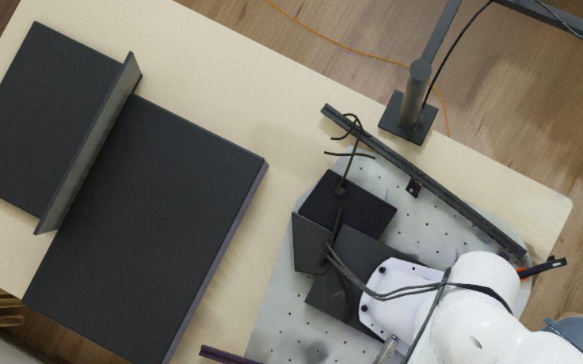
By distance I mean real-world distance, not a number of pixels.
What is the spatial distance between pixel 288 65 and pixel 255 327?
535 mm

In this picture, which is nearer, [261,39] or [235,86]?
[235,86]

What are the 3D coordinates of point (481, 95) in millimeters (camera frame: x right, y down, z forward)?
(556, -254, 2347)

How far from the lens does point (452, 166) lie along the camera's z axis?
1.589 meters

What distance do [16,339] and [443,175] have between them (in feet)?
4.692

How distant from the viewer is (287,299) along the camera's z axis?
1.573m

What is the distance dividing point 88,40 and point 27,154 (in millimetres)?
270

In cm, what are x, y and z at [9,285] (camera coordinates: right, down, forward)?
(-57.7, 21.1, 162.8)

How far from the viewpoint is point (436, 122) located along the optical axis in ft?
7.708

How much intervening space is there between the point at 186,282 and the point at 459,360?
73.0 centimetres

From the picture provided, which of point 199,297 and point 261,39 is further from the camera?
point 261,39

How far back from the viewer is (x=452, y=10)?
124.5cm

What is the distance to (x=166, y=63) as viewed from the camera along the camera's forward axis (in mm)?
1657

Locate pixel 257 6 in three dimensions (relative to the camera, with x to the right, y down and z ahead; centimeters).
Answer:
(-10.3, -53.6, 244.4)

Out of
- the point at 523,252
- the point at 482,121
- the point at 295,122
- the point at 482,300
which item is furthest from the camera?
the point at 482,121

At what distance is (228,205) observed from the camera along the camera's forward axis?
152.3 centimetres

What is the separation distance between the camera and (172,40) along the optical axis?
166.1cm

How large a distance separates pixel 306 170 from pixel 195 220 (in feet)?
0.821

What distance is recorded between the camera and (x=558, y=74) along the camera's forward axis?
7.654ft

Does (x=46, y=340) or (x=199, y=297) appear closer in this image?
(x=199, y=297)

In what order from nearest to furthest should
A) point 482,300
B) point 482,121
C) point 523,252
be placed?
1. point 482,300
2. point 523,252
3. point 482,121

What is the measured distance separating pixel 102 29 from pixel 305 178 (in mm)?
531

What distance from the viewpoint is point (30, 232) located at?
163.7 centimetres
